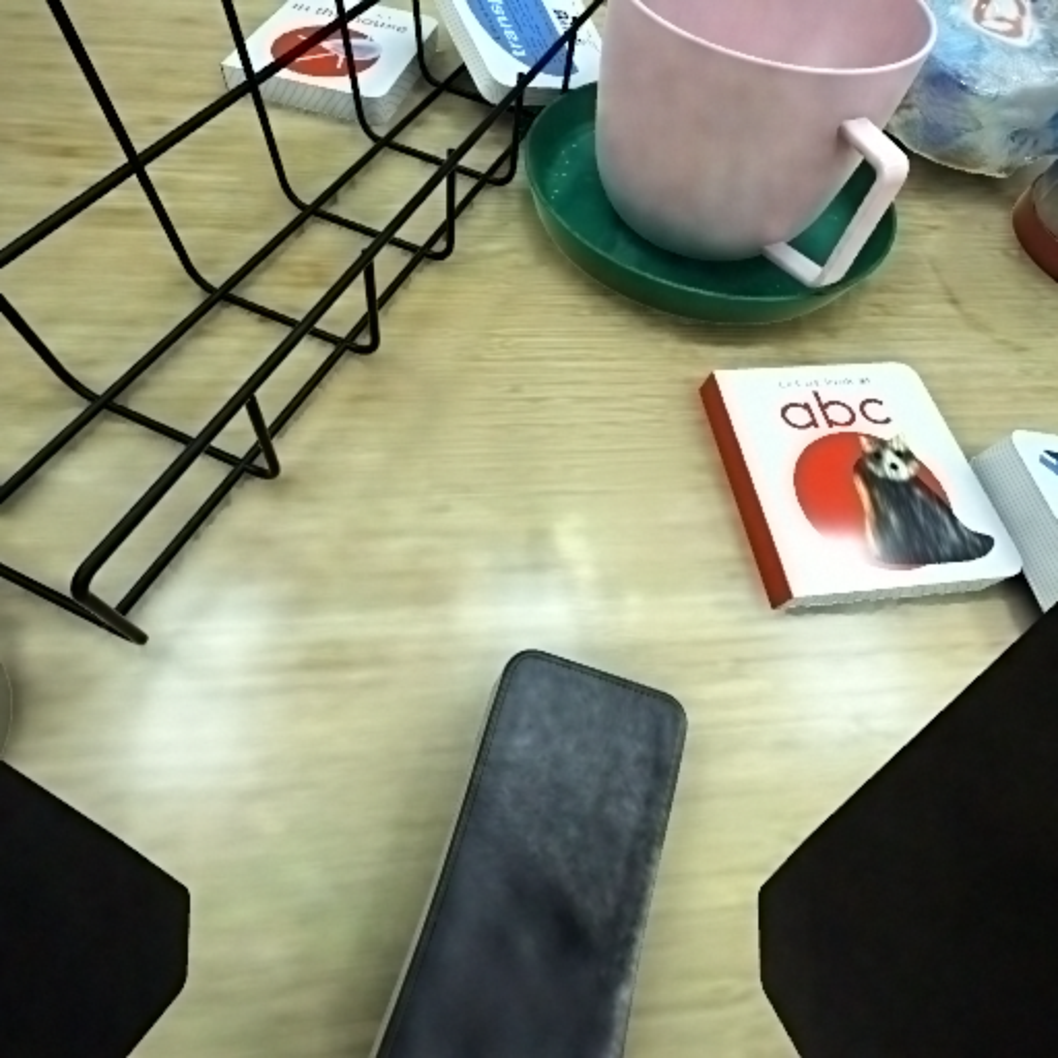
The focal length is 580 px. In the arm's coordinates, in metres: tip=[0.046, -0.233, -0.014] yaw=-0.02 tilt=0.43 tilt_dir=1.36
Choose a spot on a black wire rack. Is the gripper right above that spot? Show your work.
Black wire rack: pixel (87, 604)
Where the gripper would land: (471, 893)
Gap right in the picture ≈ -0.094 m
Gap up in the picture ≈ 0.059 m
Picture right, in the arm's axes = (cos(yaw), sin(yaw)) = (cos(-0.02), sin(-0.02)) = (1.000, -0.020)
Picture up, in the arm's axes = (-sin(yaw), cos(yaw)) = (0.020, 1.000)
Move = gap right · picture right + gap up · picture up = -0.094 · (1.000, -0.020) + 0.059 · (0.020, 1.000) = (-0.093, 0.061) m
Target = tip + move = (0.046, -0.233) + (-0.093, 0.061) = (-0.047, -0.172) m
Distance to move = √((-0.093)² + 0.061²) = 0.111 m
Lined up (within 0.02 m)? 0.111 ≥ 0.02, so no
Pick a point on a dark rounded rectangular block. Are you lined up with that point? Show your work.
Dark rounded rectangular block: pixel (600, 749)
Where the gripper would land: (471, 893)
Gap right in the picture ≈ 0.030 m
Gap up in the picture ≈ 0.031 m
Picture right, in the arm's axes = (cos(yaw), sin(yaw)) = (cos(-0.02), sin(-0.02)) = (1.000, -0.020)
Picture up, in the arm's axes = (-sin(yaw), cos(yaw)) = (0.020, 1.000)
Move = gap right · picture right + gap up · picture up = 0.030 · (1.000, -0.020) + 0.031 · (0.020, 1.000) = (0.031, 0.030) m
Target = tip + move = (0.046, -0.233) + (0.031, 0.030) = (0.077, -0.203) m
Distance to move = √(0.031² + 0.030²) = 0.043 m
Lined up (within 0.02 m)? 0.043 ≥ 0.02, so no
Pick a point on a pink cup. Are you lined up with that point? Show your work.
Pink cup: pixel (771, 118)
Where the gripper would land: (471, 893)
Gap right in the picture ≈ 0.094 m
Gap up in the picture ≈ 0.238 m
Picture right, in the arm's axes = (cos(yaw), sin(yaw)) = (cos(-0.02), sin(-0.02)) = (1.000, -0.020)
Picture up, in the arm's axes = (-sin(yaw), cos(yaw)) = (0.020, 1.000)
Move = gap right · picture right + gap up · picture up = 0.094 · (1.000, -0.020) + 0.238 · (0.020, 1.000) = (0.099, 0.236) m
Target = tip + move = (0.046, -0.233) + (0.099, 0.236) = (0.145, 0.003) m
Distance to move = √(0.099² + 0.236²) = 0.256 m
Lined up (within 0.02 m)? 0.256 ≥ 0.02, so no
